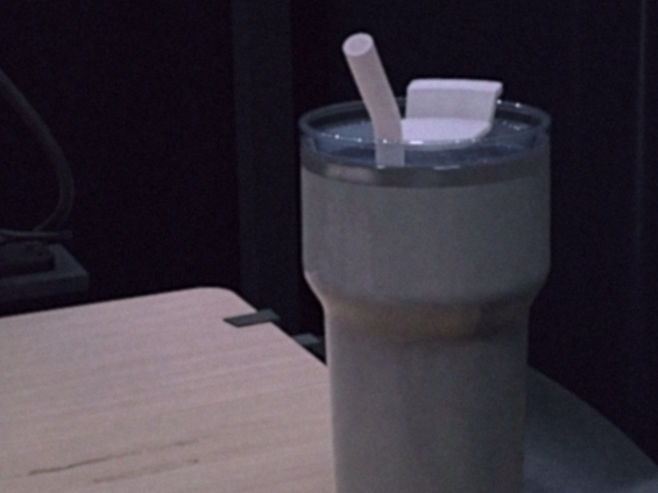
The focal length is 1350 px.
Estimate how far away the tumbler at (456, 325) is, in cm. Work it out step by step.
Physical size ≈ 8.0 cm
Endpoints: (326, 326), (527, 325)
Apparent size = sqrt((527 - 326)^2 + (326 - 325)^2) = 201 px
Distance = focal length * physical size / apparent size = 1350 * 8.0 / 201 = 53.7 cm
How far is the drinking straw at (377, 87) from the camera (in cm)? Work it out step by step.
Physical size ≈ 1.1 cm
Endpoints: (361, 94), (388, 84)
Apparent size = sqrt((388 - 361)^2 + (94 - 84)^2) = 29 px
Distance = focal length * physical size / apparent size = 1350 * 1.1 / 29 = 51.2 cm
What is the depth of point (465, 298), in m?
0.504
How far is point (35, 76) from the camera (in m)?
2.386
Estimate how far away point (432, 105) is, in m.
0.579
